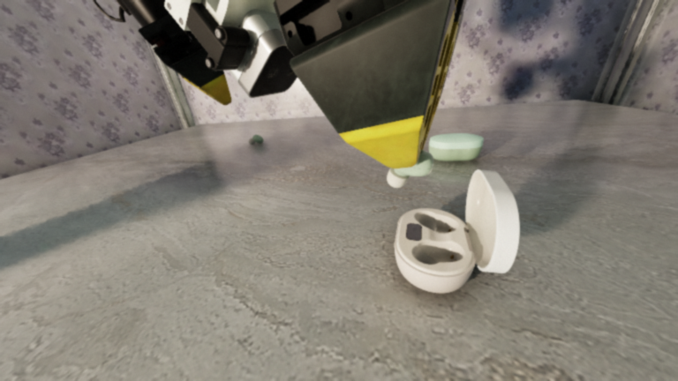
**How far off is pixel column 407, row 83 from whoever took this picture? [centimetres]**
7.4 centimeters

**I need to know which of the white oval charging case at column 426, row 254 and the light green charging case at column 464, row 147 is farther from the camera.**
The light green charging case

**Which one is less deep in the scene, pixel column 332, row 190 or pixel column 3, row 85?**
Pixel column 332, row 190

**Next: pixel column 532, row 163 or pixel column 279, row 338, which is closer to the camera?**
Pixel column 279, row 338

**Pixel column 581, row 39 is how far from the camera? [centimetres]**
50.7 centimeters

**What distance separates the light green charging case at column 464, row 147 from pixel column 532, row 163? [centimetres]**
7.2 centimeters

